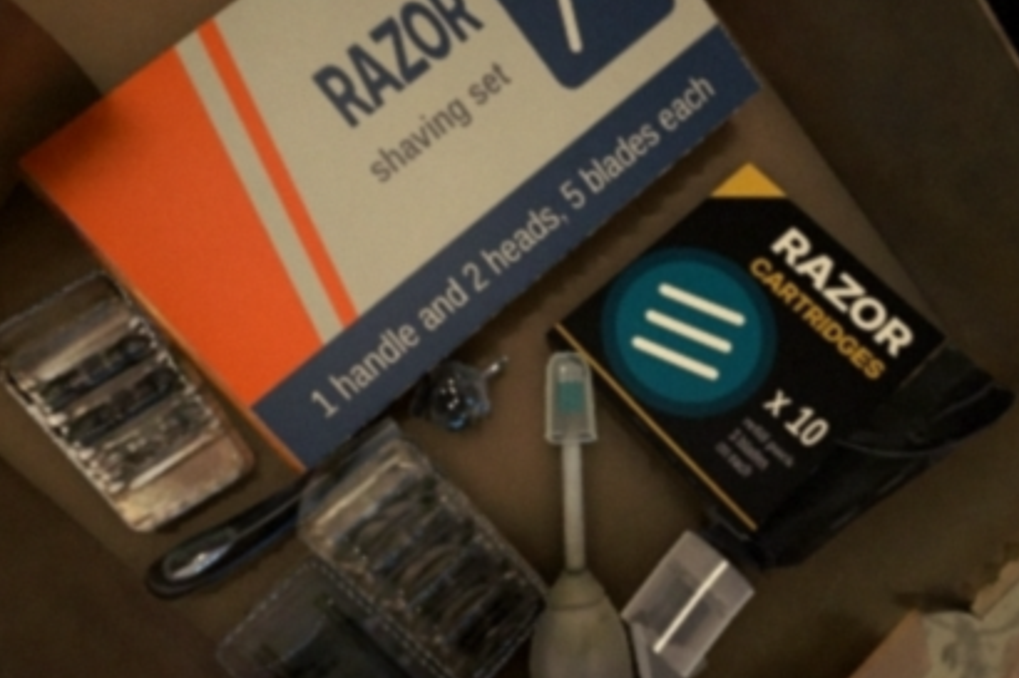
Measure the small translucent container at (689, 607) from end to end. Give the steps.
Actual size ≈ 4.8 cm
Edges: (638, 671), (725, 559)
Size in pixels = √((725 − 638)² + (671 − 559)²) = 142 px
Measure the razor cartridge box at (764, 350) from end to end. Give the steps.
Actual size ≈ 11.2 cm
Edges: (666, 233), (887, 496)
Size in pixels = √((887 − 666)² + (496 − 233)²) = 344 px
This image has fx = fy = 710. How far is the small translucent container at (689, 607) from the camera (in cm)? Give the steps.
Depth = focal length × actual size ÷ size in pixels = 710 × 4.8 ÷ 142 = 24.0 cm
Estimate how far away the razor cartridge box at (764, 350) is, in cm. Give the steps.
Depth = focal length × actual size ÷ size in pixels = 710 × 11.2 ÷ 344 = 23.1 cm
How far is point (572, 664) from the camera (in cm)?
22.9
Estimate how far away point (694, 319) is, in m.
0.236
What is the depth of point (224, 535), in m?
0.217
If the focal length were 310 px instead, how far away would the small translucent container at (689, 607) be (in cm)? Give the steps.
Depth = focal length × actual size ÷ size in pixels = 310 × 4.8 ÷ 142 = 10.5 cm
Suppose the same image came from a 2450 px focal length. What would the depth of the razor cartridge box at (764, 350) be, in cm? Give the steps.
Depth = focal length × actual size ÷ size in pixels = 2450 × 11.2 ÷ 344 = 79.8 cm
